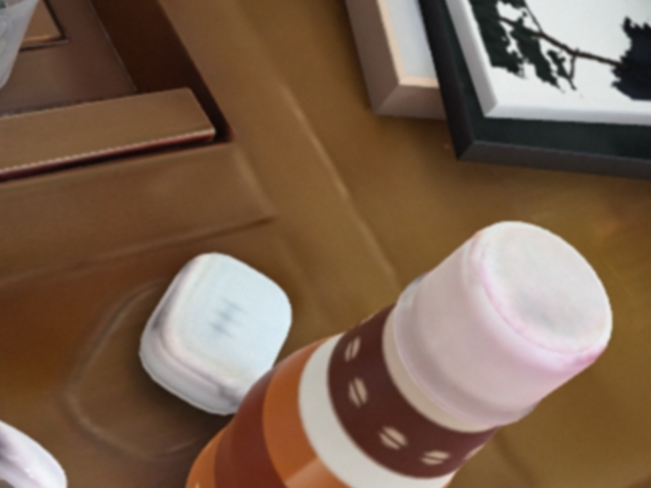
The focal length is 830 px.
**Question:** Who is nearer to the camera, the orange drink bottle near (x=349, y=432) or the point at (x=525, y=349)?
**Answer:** point at (x=525, y=349)

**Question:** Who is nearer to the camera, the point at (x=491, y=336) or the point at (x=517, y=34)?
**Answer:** point at (x=491, y=336)

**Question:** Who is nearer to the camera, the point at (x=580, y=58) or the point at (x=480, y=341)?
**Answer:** point at (x=480, y=341)

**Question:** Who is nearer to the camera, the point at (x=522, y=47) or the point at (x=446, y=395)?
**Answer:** point at (x=446, y=395)

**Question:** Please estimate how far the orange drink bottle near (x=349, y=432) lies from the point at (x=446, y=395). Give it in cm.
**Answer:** 3.0

